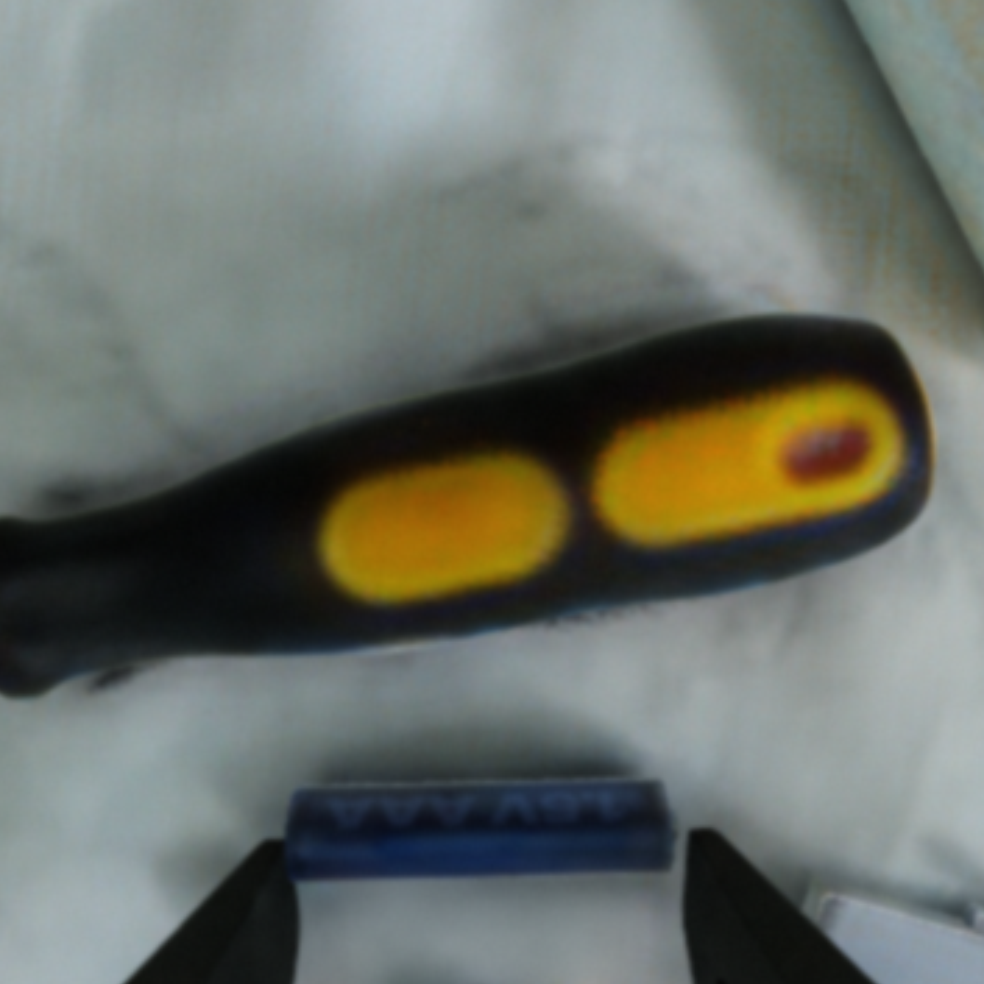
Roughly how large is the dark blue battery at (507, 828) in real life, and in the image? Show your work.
Physical size: about 4.3 cm
Edges: (284, 834), (677, 825)
Apparent size = sqrt((677 - 284)^2 + (834 - 825)^2) = 393 px
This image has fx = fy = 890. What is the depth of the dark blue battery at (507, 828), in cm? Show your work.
Distance from the camera = focal length * physical size / apparent size = 890 * 4.3 / 393 = 9.7 cm
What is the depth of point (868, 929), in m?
0.105
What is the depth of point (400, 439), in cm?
8.5
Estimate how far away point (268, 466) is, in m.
0.088
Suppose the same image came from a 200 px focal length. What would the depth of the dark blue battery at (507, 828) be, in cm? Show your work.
Distance from the camera = focal length * physical size / apparent size = 200 * 4.3 / 393 = 2.2 cm
